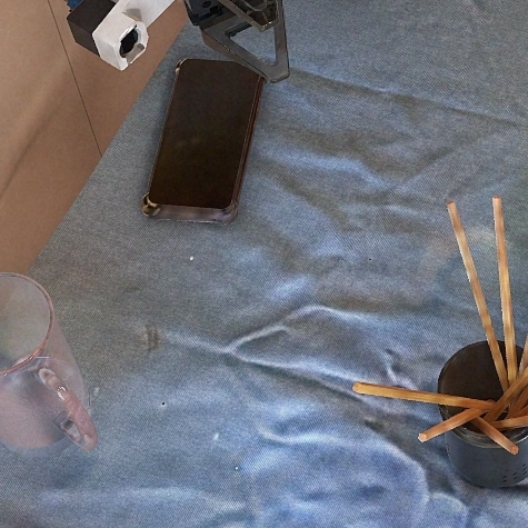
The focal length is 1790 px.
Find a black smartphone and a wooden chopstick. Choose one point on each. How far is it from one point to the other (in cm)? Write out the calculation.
Black smartphone: pixel (226, 128), depth ≈ 154.9 cm
Wooden chopstick: pixel (508, 395), depth ≈ 132.1 cm
Offset in the image plane ≈ 31.1 cm
Depth offset = 154.9 - 132.1 = 22.8 cm
Straight-line distance = sqrt(offset in the image plane^2 + depth offset^2) = sqrt(31.1^2 + 22.8^2) = 38.6 cm
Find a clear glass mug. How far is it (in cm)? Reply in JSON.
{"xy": [40, 411], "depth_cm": 135.7}
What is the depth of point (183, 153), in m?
1.540
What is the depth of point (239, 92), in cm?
156.8
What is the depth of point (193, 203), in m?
1.513
